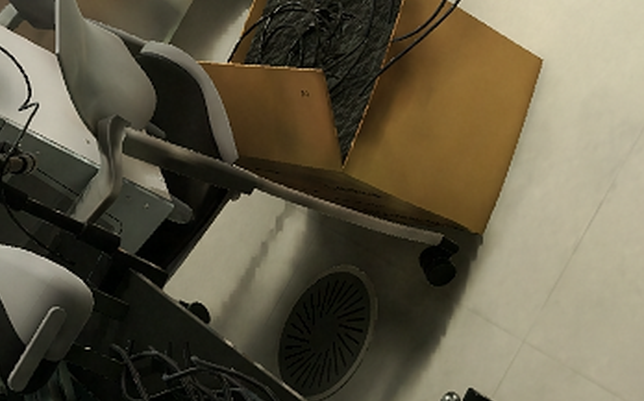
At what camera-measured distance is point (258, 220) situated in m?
3.13

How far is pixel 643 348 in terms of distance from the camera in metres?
2.31

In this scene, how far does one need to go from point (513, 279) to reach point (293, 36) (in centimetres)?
55.8

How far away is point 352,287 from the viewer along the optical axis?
2.84 m

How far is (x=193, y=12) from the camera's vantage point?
3656mm

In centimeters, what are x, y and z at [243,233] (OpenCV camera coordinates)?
(-15.0, 6.4, 315.1)

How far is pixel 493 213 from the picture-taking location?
2655 mm

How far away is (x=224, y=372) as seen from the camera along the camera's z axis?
1.64 metres

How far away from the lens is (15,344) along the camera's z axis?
1712mm

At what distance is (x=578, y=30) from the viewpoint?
8.817ft

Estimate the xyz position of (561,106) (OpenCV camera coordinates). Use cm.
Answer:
(38.4, -15.1, 264.1)

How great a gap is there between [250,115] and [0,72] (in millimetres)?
442

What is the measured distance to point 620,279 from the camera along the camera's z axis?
94.26 inches

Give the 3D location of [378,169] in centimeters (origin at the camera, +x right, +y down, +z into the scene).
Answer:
(8.6, -4.8, 250.4)
